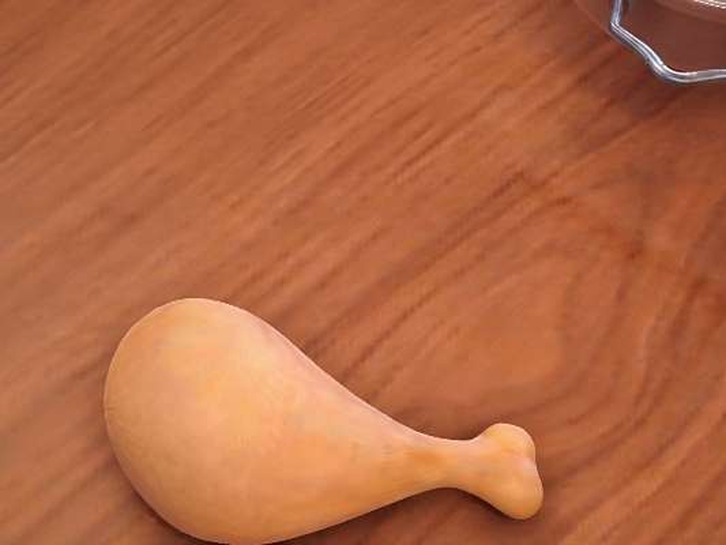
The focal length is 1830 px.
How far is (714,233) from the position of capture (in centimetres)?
42.5

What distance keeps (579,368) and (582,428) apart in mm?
16

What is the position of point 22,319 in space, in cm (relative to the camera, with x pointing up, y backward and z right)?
(-1.0, -40.2, -7.5)

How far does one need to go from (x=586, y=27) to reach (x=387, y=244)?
90mm

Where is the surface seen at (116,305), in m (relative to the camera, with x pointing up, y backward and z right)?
(-0.007, -0.405, -0.055)

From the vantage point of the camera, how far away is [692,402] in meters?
0.395

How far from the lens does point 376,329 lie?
1.326 feet

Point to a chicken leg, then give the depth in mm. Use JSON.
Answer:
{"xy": [198, 393], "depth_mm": 345}

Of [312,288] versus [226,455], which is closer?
[226,455]

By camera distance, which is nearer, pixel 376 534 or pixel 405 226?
pixel 376 534

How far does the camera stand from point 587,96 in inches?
17.77

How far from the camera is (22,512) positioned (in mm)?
371

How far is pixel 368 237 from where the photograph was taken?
1.379 ft

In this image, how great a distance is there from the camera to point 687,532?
0.375 m

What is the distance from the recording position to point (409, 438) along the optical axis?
0.365 metres

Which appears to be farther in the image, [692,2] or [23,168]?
[23,168]

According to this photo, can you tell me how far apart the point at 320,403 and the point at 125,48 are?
0.450 feet

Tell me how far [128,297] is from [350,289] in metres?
0.050
